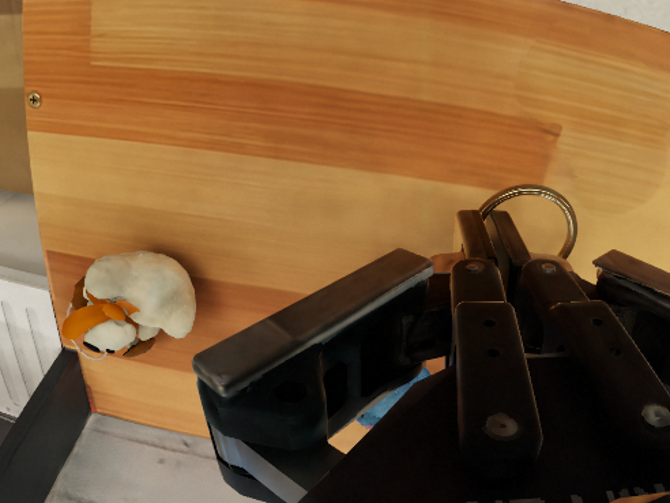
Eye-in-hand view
How far left/right must the TCP travel to sit in line with the white plush toy seen at [151, 307]?

left: 125 millimetres

According to the camera on the gripper, do we move up or down to point at the white plush toy seen at [151, 307]?

down

How far ahead of the fingertips, along the approach axis, is the white plush toy seen at [151, 307]?

~9 millimetres

